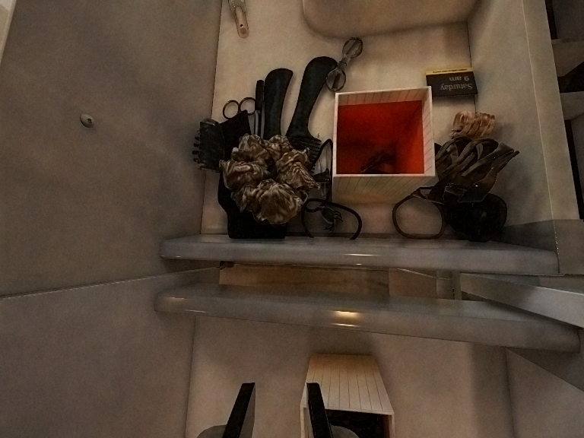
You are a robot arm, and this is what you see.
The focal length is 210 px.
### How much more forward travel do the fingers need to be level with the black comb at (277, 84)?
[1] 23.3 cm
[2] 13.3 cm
2

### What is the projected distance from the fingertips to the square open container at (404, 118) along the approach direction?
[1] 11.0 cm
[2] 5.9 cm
2

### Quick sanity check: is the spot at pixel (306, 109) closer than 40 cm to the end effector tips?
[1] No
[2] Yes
2

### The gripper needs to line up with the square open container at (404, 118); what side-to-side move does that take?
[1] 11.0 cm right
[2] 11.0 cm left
1

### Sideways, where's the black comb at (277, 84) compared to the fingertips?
1.2 cm left

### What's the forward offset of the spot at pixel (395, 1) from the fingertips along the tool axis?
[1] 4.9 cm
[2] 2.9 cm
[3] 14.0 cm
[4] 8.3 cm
4

